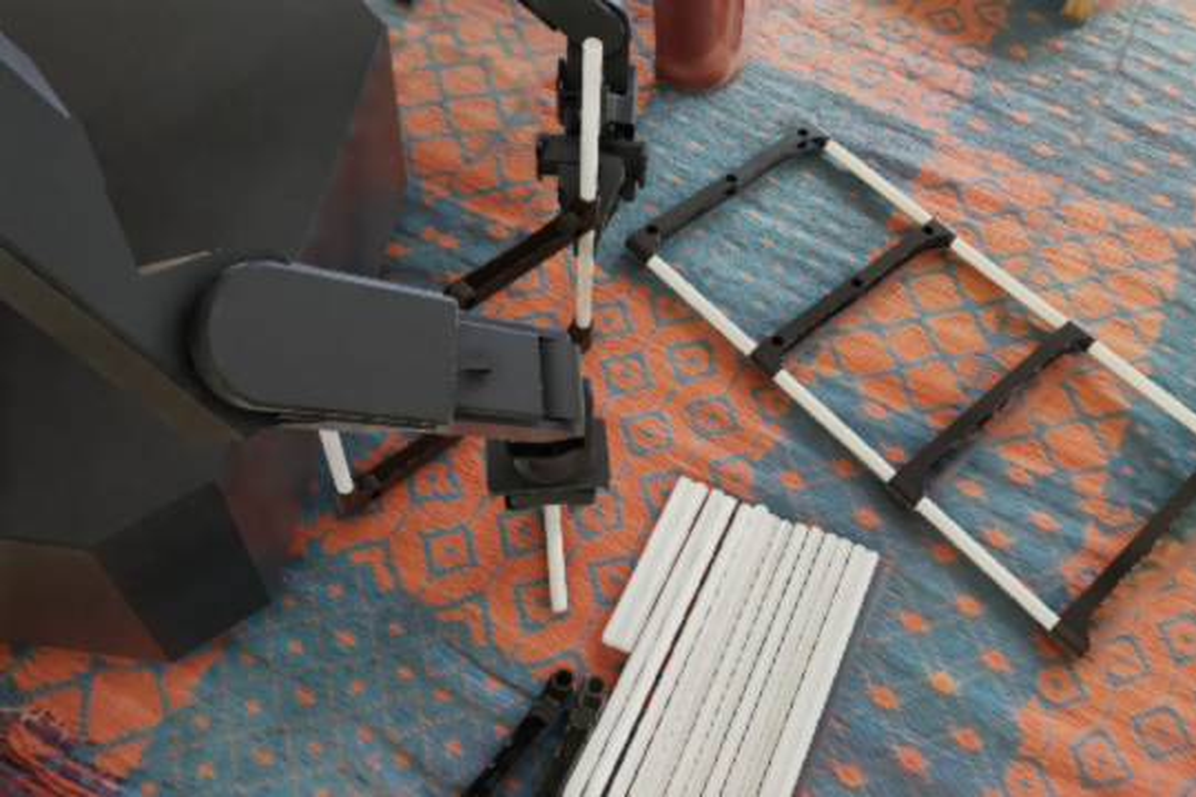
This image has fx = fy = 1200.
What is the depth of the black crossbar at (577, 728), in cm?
95.0
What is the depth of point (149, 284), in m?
0.616
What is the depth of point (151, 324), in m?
0.616
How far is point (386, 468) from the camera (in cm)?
111.0
